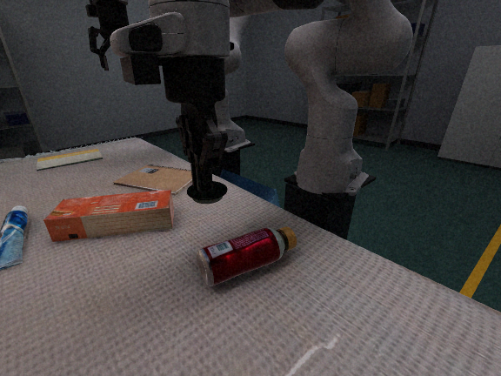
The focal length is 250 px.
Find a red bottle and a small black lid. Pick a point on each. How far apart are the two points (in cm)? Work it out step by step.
Red bottle: pixel (230, 265), depth ≈ 35.7 cm
Small black lid: pixel (199, 198), depth ≈ 35.0 cm
Offset across the image ≈ 10.7 cm
Depth offset = 35.7 - 35.0 = 0.7 cm
Total distance = √(offset across the image² + depth offset²) = √(10.7² + 0.7²) = 10.7 cm
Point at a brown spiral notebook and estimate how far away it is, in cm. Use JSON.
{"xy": [163, 175], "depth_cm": 75.9}
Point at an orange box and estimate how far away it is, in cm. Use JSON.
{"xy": [85, 219], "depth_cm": 47.3}
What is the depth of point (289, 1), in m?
0.267
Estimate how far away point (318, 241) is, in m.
0.466
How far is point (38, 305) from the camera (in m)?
0.353
